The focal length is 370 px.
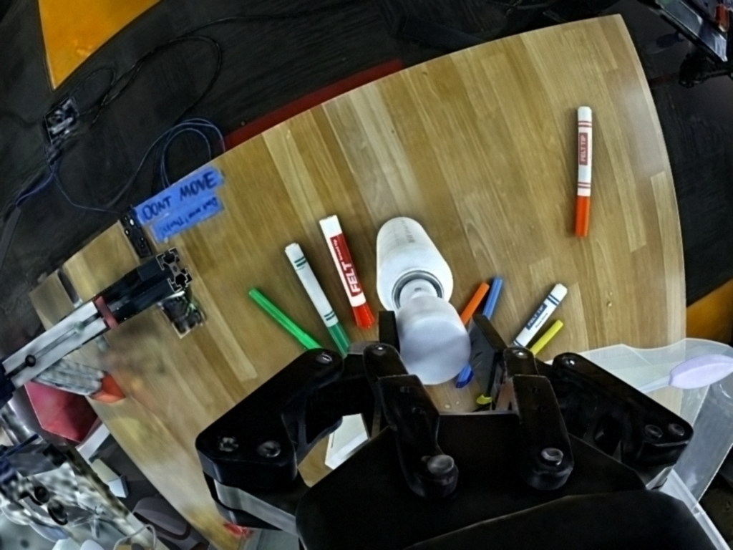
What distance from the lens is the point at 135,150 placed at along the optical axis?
1063mm

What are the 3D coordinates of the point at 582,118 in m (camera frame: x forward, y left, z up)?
(0.307, -0.220, 0.159)

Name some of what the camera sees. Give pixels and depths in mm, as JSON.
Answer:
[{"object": "white marker", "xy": [560, 293], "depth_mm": 360}, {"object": "red marker", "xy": [338, 241], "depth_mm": 350}]

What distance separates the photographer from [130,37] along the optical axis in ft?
3.069

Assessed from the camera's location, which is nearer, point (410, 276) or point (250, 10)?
point (410, 276)

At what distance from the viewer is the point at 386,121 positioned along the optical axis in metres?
0.331

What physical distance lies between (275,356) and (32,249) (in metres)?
1.633

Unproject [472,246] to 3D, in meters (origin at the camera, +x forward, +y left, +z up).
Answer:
(0.364, -0.108, 0.029)

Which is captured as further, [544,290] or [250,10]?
[250,10]

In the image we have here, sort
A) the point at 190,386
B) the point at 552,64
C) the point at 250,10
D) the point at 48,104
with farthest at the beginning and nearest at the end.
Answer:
the point at 48,104
the point at 250,10
the point at 190,386
the point at 552,64

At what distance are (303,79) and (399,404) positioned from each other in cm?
111.8

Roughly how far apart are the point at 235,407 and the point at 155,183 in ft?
4.181

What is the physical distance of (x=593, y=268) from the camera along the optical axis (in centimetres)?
36.5

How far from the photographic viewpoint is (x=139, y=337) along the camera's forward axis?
16.25 inches

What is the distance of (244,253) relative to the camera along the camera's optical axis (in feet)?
1.228

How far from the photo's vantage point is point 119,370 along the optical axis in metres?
0.432

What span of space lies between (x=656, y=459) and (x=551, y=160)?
1.093 ft

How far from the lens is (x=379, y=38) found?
0.948 m
